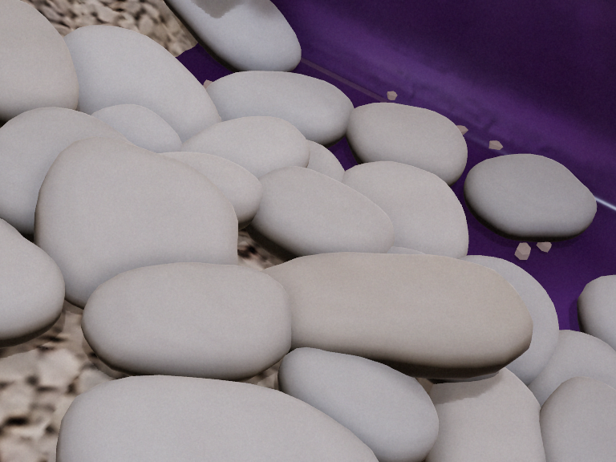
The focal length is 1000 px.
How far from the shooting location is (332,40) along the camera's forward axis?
249 mm

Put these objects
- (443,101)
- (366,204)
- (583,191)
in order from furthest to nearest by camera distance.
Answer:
(443,101), (583,191), (366,204)

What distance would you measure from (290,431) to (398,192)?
0.085 metres

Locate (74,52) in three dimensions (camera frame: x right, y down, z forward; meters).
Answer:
(-0.046, -0.035, 0.195)

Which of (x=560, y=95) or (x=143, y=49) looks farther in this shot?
(x=560, y=95)

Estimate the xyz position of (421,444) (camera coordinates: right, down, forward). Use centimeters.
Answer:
(1.5, 2.9, 13.6)

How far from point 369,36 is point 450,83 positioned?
2.3 cm

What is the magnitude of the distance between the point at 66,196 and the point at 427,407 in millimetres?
59

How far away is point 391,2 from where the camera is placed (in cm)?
23.8

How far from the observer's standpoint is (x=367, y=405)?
13.4 cm

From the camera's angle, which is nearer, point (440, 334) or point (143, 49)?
point (440, 334)

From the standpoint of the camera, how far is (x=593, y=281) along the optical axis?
19.8 cm

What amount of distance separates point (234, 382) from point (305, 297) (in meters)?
0.024

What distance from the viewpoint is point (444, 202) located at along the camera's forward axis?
20.1 centimetres

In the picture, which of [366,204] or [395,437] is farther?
[366,204]

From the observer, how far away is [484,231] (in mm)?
217

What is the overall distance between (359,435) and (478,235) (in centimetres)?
9.3

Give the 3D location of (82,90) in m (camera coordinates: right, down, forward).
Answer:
(-0.044, -0.027, 0.192)

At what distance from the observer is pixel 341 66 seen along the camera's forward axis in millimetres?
250

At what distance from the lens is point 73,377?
13.1cm

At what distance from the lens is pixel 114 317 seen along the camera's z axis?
0.426 feet

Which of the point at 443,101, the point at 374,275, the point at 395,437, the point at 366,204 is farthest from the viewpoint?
the point at 443,101

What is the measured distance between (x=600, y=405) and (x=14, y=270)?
0.091 metres
